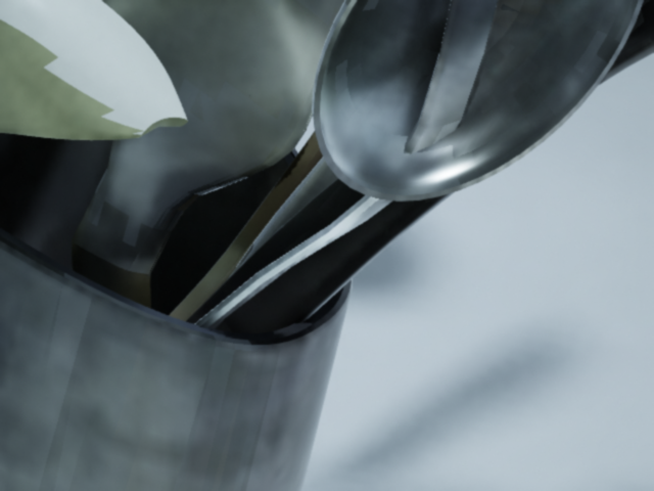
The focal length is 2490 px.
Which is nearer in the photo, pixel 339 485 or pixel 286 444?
pixel 286 444

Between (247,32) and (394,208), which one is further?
(247,32)

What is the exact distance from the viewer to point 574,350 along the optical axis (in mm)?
765

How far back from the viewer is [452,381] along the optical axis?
2.441 feet

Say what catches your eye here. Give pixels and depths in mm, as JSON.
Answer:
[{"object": "silver ladle", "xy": [412, 62], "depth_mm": 467}]

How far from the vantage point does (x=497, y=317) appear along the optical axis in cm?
77.6

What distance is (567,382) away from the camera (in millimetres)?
750

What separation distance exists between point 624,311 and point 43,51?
343 mm

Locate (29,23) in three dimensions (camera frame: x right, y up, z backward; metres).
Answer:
(-0.058, 0.043, -0.481)

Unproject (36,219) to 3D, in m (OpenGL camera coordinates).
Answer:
(-0.078, 0.007, -0.668)

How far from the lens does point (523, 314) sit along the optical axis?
779 millimetres

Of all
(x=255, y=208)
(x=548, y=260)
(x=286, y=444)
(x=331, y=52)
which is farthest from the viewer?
(x=548, y=260)

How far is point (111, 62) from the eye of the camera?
0.487 m

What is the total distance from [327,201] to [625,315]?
285 mm

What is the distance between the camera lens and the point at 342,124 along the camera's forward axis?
1.521 ft

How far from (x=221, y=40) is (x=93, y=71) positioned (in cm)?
7.3

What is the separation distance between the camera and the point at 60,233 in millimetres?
662

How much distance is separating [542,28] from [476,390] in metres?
0.284
